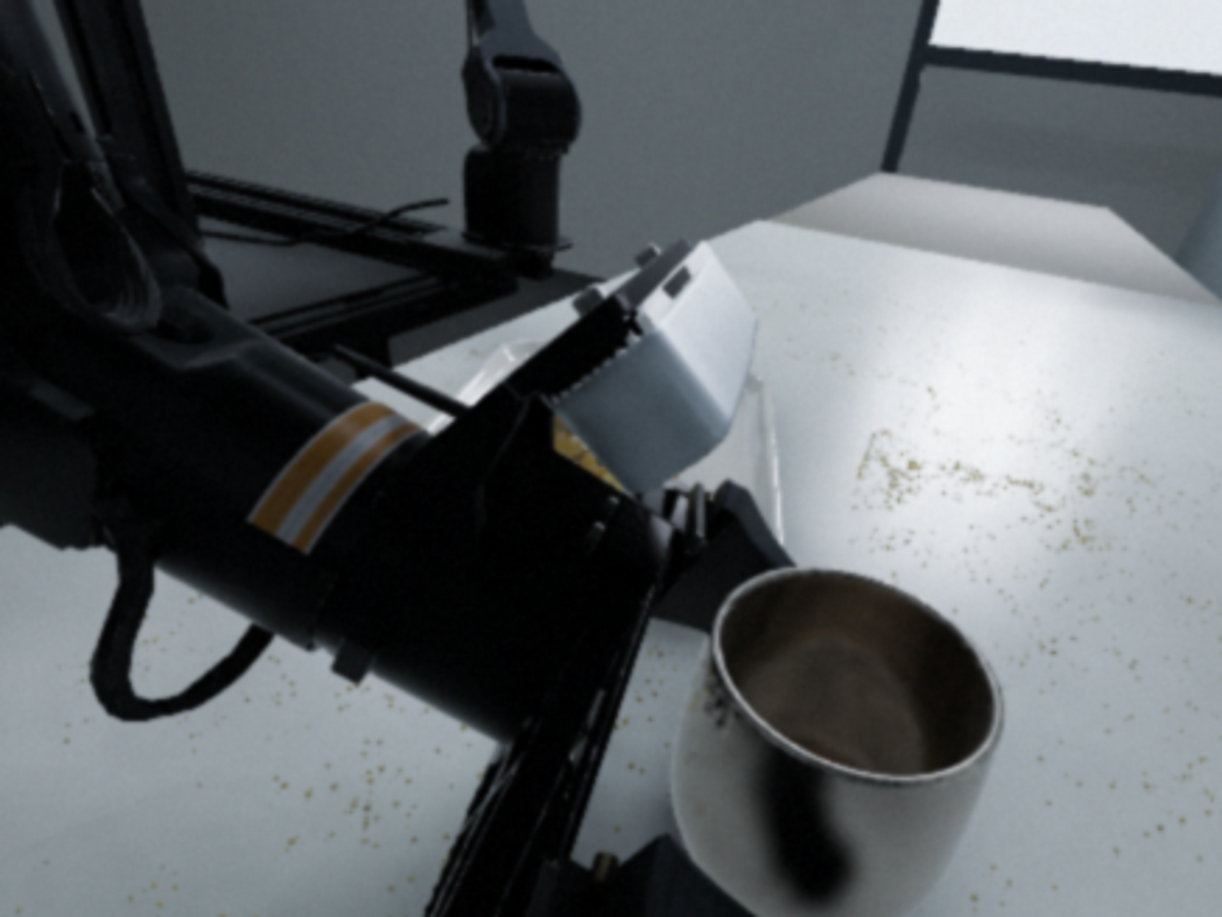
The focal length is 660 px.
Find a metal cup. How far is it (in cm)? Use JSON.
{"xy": [843, 680], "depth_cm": 19.8}
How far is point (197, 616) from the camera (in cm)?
24.2
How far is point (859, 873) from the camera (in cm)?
13.6
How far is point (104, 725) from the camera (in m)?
0.20
